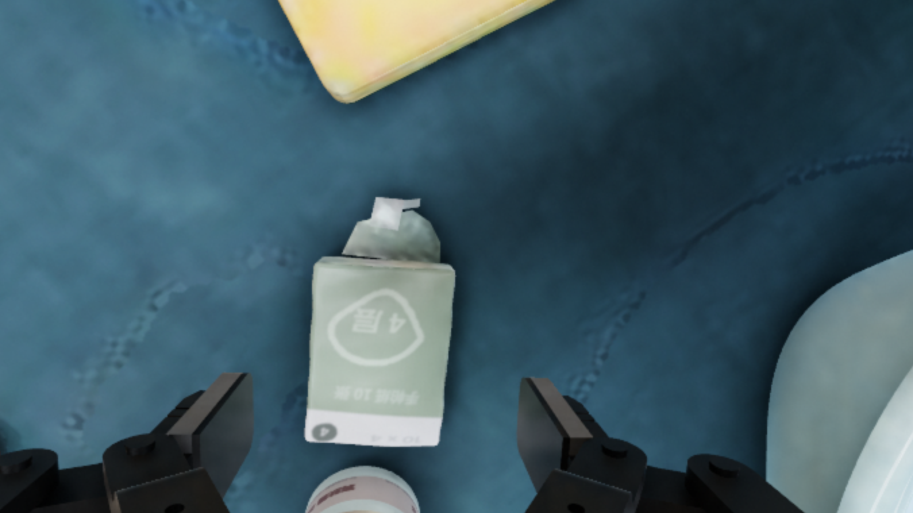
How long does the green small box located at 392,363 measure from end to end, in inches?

4.0 in.

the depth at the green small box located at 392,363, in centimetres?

21.0 cm.

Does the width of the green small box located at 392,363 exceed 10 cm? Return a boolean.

False

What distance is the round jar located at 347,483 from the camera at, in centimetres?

22.2 cm.

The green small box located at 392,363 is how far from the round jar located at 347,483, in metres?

0.058 m.

